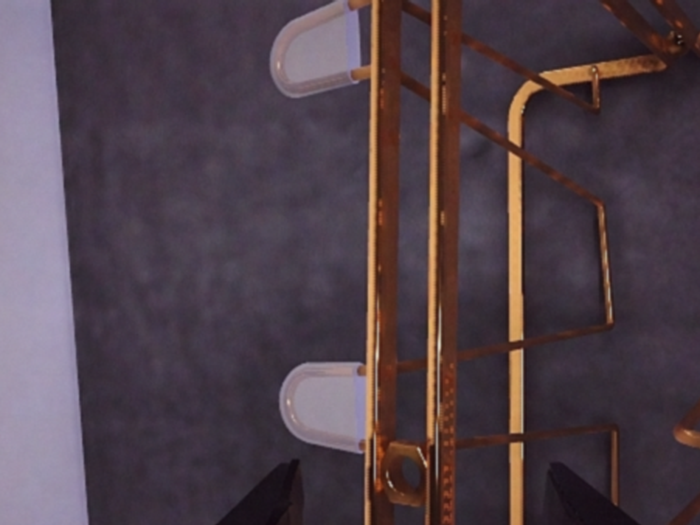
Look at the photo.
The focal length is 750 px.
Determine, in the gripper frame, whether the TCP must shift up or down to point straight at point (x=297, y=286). down
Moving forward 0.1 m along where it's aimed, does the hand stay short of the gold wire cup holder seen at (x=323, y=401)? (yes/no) no
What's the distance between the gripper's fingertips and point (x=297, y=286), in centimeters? 25.1 cm
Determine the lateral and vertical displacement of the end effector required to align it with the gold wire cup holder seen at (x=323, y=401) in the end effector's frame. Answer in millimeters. left by 21 mm, down by 20 mm
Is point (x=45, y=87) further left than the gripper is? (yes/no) yes
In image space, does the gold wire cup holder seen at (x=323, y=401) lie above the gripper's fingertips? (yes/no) yes
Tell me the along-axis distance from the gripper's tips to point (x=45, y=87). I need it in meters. 0.375 m
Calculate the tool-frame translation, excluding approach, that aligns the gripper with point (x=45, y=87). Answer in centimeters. left by 22.2 cm, down by 3.5 cm
